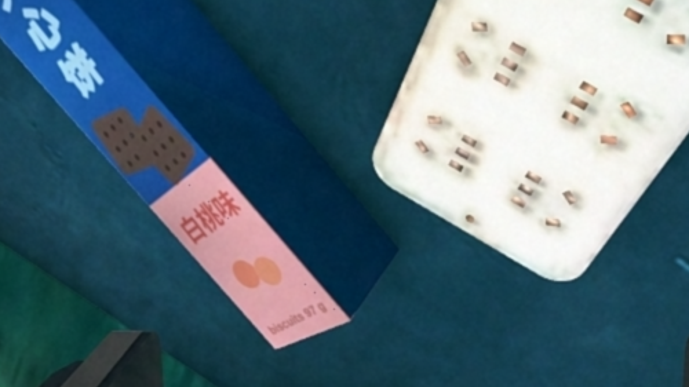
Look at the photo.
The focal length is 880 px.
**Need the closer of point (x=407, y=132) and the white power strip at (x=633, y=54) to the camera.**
the white power strip at (x=633, y=54)

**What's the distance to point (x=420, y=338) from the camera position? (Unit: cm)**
43.0cm

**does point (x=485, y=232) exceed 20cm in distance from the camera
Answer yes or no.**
yes

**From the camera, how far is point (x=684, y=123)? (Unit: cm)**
27.3cm

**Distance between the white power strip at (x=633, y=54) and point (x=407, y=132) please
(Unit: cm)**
9.0cm

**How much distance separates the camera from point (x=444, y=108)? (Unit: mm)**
312mm

